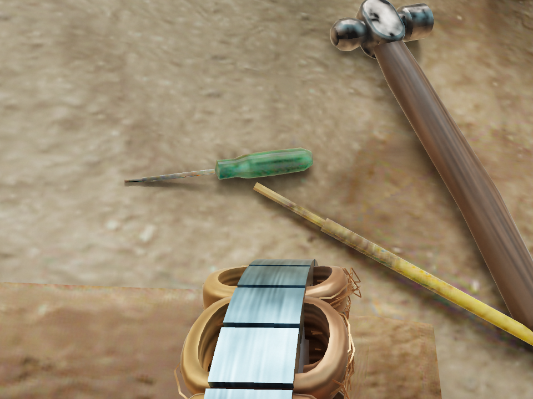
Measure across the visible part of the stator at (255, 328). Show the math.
Real size ~ 4.7 cm
Endpoints: (190, 328), (350, 328)
Size in the image = 350 - 190 = 160 px
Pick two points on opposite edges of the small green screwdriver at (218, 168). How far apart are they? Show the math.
Real size ~ 14.8 cm
Endpoints: (124, 181), (313, 157)
Size in the image = sqrt((313 - 124)**2 + (181 - 157)**2) = 191 px
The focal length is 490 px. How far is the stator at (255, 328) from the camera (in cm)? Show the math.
Depth = focal length * real size / size in the image = 490 * 4.7 / 160 = 14.4 cm
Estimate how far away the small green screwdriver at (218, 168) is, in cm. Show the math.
Depth = focal length * real size / size in the image = 490 * 14.8 / 191 = 38.0 cm
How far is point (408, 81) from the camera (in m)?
0.455
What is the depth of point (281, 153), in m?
0.397
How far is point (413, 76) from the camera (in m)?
0.457
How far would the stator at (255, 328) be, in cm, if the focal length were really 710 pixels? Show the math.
Depth = focal length * real size / size in the image = 710 * 4.7 / 160 = 20.9 cm
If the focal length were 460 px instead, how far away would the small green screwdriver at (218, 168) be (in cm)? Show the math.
Depth = focal length * real size / size in the image = 460 * 14.8 / 191 = 35.6 cm
